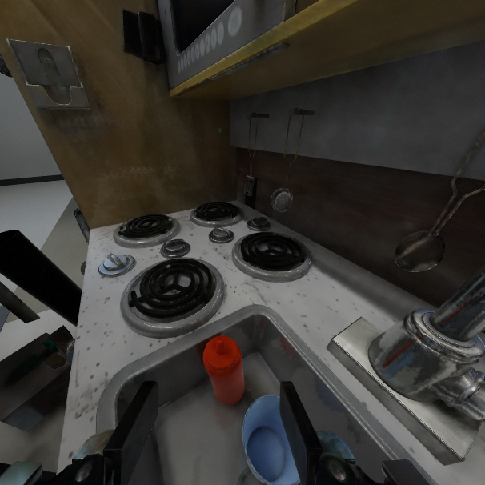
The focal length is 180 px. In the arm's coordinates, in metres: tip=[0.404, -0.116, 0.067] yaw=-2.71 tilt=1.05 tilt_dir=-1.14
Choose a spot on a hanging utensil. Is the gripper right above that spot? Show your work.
Hanging utensil: pixel (282, 205)
Spot straight below the gripper: (224, 429)
Gap right in the image ≈ 0.102 m
Gap up in the image ≈ 0.262 m
Image right, in the arm's axes = (cos(yaw), sin(yaw)) = (cos(-2.71), sin(-2.71)) = (-0.908, -0.418)
Image up, in the arm's axes = (-sin(yaw), cos(yaw)) = (0.418, -0.908)
Move = gap right × image right + gap up × image up = 0.102 × (-0.908, -0.418) + 0.262 × (0.418, -0.908) = (0.017, -0.281) m
Target = tip + move = (0.404, -0.116) + (0.017, -0.281) = (0.421, -0.397) m
Length of the move = √(0.017² + (-0.281)²) = 0.282 m
Lined up (within 0.02 m)? 0.282 ≥ 0.02, so no
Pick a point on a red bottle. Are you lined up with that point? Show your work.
Red bottle: pixel (222, 350)
Spot straight below the gripper: (224, 429)
Gap right in the image ≈ 0.000 m
Gap up in the image ≈ 0.030 m
Image right, in the arm's axes = (cos(yaw), sin(yaw)) = (cos(-2.71), sin(-2.71)) = (-0.908, -0.418)
Image up, in the arm's axes = (-sin(yaw), cos(yaw)) = (0.418, -0.908)
Move = gap right × image right + gap up × image up = 0.000 × (-0.908, -0.418) + 0.030 × (0.418, -0.908) = (0.013, -0.027) m
Target = tip + move = (0.404, -0.116) + (0.013, -0.027) = (0.417, -0.143) m
Length of the move = √(0.013² + (-0.027)²) = 0.030 m
Lined up (within 0.02 m)? 0.030 ≥ 0.02, so no
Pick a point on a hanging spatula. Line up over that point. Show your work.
Hanging spatula: pixel (251, 178)
Spot straight below the gripper: (224, 429)
Gap right in the image ≈ 0.055 m
Gap up in the image ≈ 0.345 m
Image right, in the arm's axes = (cos(yaw), sin(yaw)) = (cos(-2.71), sin(-2.71)) = (-0.908, -0.418)
Image up, in the arm's axes = (-sin(yaw), cos(yaw)) = (0.418, -0.908)
Move = gap right × image right + gap up × image up = 0.055 × (-0.908, -0.418) + 0.345 × (0.418, -0.908) = (0.094, -0.336) m
Target = tip + move = (0.404, -0.116) + (0.094, -0.336) = (0.498, -0.452) m
Length of the move = √(0.094² + (-0.336)²) = 0.349 m
Lined up before moving (within 0.02 m)? 0.349 ≥ 0.02, so no
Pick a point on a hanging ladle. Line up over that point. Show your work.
Hanging ladle: pixel (415, 252)
Spot straight below the gripper: (224, 429)
Gap right in the image ≈ 0.193 m
Gap up in the image ≈ 0.099 m
Image right, in the arm's axes = (cos(yaw), sin(yaw)) = (cos(-2.71), sin(-2.71)) = (-0.908, -0.418)
Image up, in the arm's axes = (-sin(yaw), cos(yaw)) = (0.418, -0.908)
Move = gap right × image right + gap up × image up = 0.193 × (-0.908, -0.418) + 0.099 × (0.418, -0.908) = (-0.134, -0.171) m
Target = tip + move = (0.404, -0.116) + (-0.134, -0.171) = (0.270, -0.287) m
Length of the move = √((-0.134)² + (-0.171)²) = 0.217 m
Lined up before moving (within 0.02 m)? 0.217 ≥ 0.02, so no
